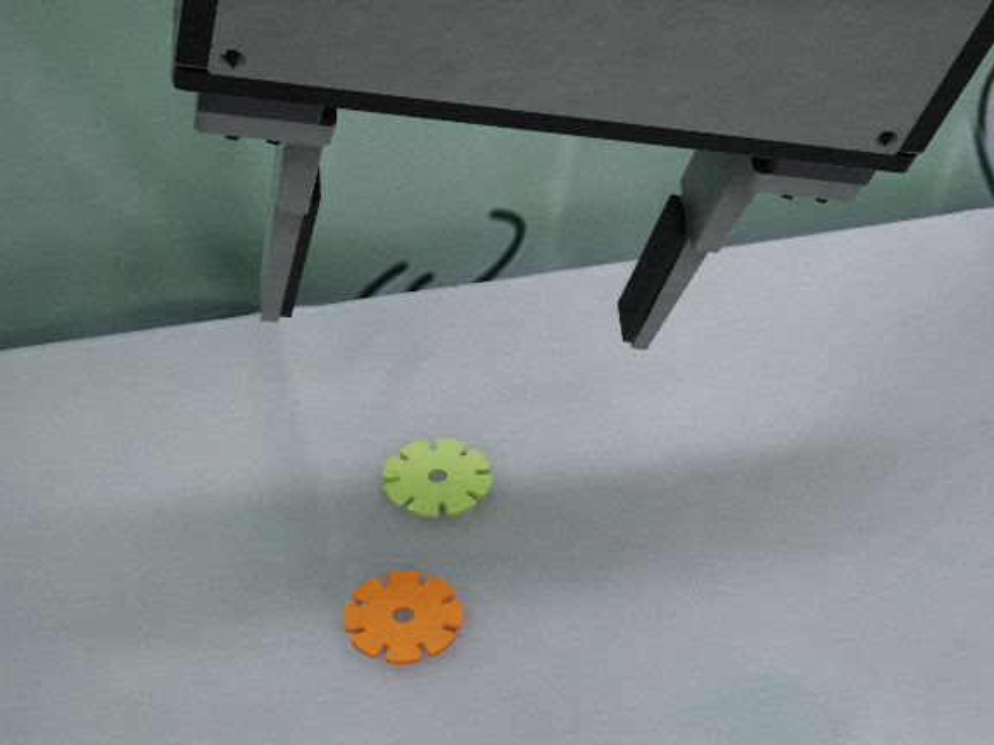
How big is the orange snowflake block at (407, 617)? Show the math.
Real size ≈ 3.2 cm
Edges: (343, 617), (462, 617)
Apparent size = 462 - 343 = 119 px
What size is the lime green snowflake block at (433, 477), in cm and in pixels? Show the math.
Real size ≈ 3.2 cm
Edges: (383, 477), (491, 477)
Apparent size = 491 - 383 = 108 px
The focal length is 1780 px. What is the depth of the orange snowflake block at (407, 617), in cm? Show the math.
Depth = focal length × real size / apparent size = 1780 × 3.2 / 119 = 47.9 cm
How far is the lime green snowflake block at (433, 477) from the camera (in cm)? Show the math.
Depth = focal length × real size / apparent size = 1780 × 3.2 / 108 = 52.7 cm
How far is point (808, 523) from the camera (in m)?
0.530
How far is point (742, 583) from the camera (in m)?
0.510
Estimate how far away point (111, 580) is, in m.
0.496
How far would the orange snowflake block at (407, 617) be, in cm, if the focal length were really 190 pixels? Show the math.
Depth = focal length × real size / apparent size = 190 × 3.2 / 119 = 5.1 cm
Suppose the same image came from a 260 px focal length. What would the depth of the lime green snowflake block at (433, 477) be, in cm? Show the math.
Depth = focal length × real size / apparent size = 260 × 3.2 / 108 = 7.7 cm
